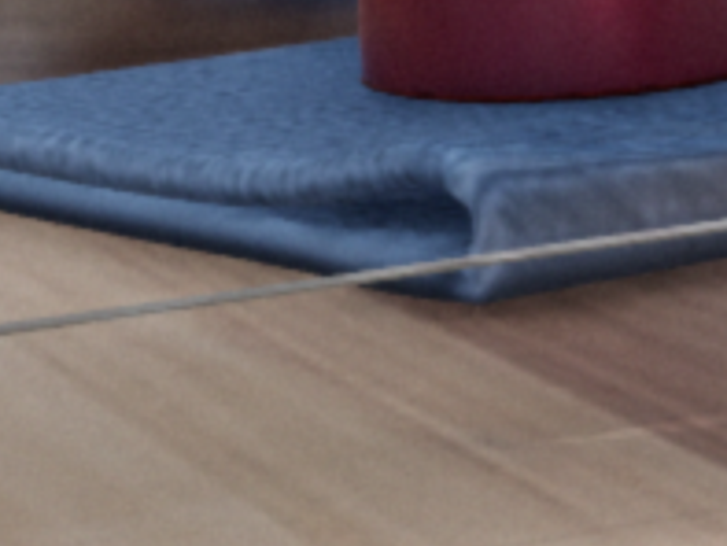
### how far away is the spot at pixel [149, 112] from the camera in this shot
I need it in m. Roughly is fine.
0.35 m.

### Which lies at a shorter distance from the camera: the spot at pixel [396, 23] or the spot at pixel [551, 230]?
The spot at pixel [551, 230].

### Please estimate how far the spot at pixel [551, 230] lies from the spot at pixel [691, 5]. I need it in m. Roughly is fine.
0.05 m.

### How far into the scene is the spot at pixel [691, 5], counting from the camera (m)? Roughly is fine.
0.34 m.

